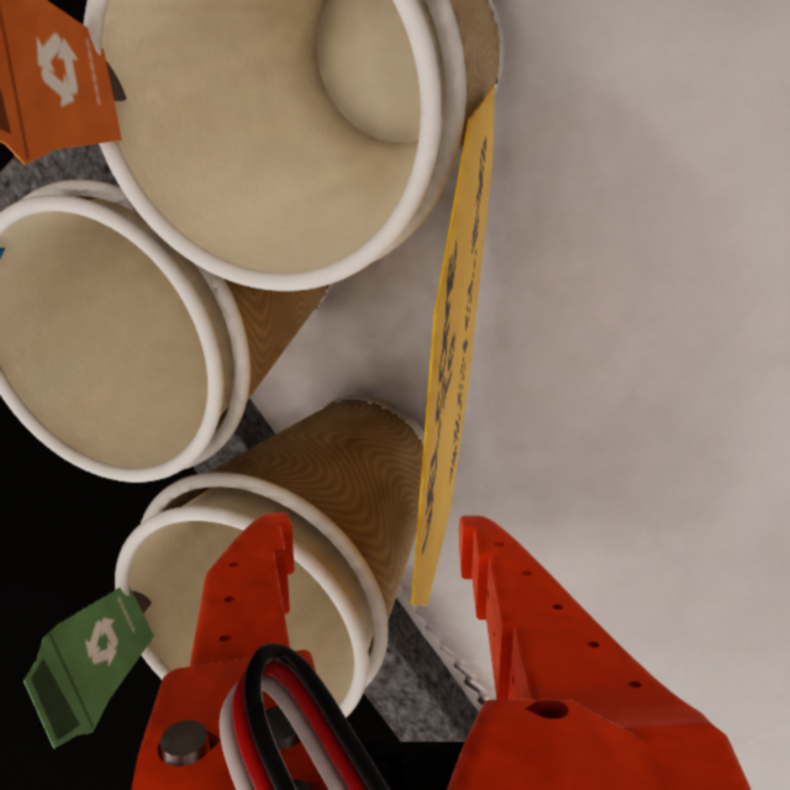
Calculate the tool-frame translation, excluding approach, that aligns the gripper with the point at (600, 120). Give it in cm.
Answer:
Right 6.3 centimetres / up 6.1 centimetres
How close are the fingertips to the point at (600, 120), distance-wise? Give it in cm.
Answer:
14.5 centimetres
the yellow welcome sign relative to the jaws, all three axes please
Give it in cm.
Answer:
Right 1.7 centimetres / up 3.2 centimetres / forward 4.2 centimetres
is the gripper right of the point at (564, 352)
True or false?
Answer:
False
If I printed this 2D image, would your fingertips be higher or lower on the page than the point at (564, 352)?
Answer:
Lower
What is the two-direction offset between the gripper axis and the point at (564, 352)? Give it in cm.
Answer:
Right 5.9 centimetres / down 1.2 centimetres
